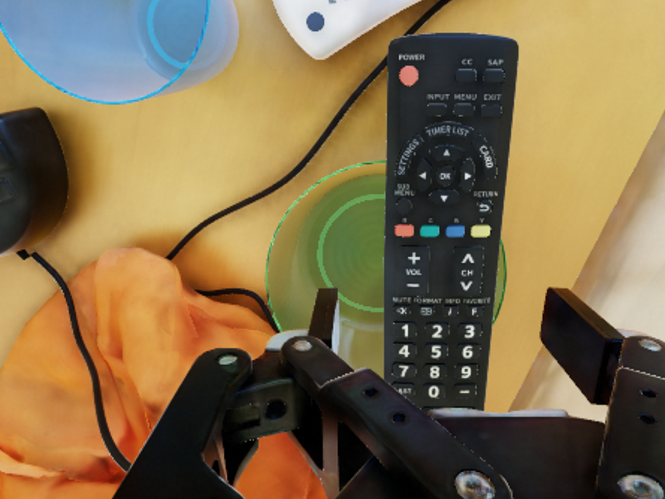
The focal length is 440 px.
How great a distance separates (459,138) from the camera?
0.17m

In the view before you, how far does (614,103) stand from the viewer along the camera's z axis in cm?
22.9

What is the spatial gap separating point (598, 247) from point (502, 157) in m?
0.16

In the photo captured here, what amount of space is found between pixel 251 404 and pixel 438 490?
0.06 metres

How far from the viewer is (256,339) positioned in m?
0.25

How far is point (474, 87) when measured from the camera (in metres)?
0.17

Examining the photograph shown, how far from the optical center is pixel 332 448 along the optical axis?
9.6 cm

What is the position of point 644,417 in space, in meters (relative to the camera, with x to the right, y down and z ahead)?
(0.059, 0.032, 0.081)

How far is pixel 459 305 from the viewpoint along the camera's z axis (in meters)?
0.20

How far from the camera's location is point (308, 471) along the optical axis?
0.24m

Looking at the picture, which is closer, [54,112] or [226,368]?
[226,368]

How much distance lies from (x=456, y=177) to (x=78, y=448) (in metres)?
0.28

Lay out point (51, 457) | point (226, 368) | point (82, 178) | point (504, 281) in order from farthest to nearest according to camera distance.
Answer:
point (51, 457) > point (82, 178) > point (504, 281) > point (226, 368)

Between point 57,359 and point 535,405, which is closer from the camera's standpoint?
point 57,359

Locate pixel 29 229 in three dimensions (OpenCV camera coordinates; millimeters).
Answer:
(-161, -11, 241)

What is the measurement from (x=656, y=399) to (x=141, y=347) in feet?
0.69

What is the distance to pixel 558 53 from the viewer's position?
8.79 inches
